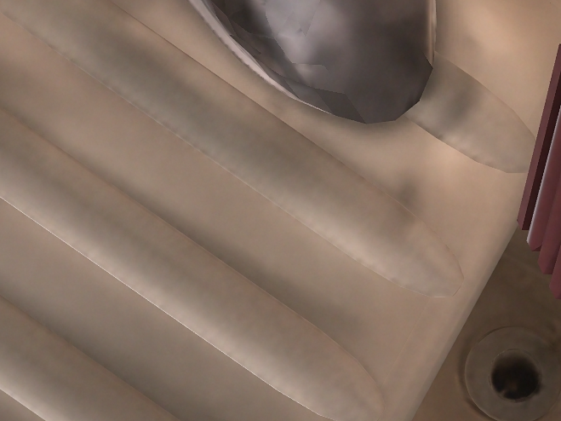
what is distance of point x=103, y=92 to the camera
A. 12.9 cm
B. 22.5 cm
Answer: A. 12.9 cm
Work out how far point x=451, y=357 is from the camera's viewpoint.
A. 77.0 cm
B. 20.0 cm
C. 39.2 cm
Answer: C. 39.2 cm
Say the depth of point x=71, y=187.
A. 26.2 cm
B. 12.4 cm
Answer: B. 12.4 cm
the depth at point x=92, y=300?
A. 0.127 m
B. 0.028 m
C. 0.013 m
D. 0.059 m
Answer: A. 0.127 m
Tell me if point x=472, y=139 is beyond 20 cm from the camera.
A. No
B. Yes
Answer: A. No
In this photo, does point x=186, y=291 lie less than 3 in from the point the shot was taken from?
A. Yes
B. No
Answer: B. No
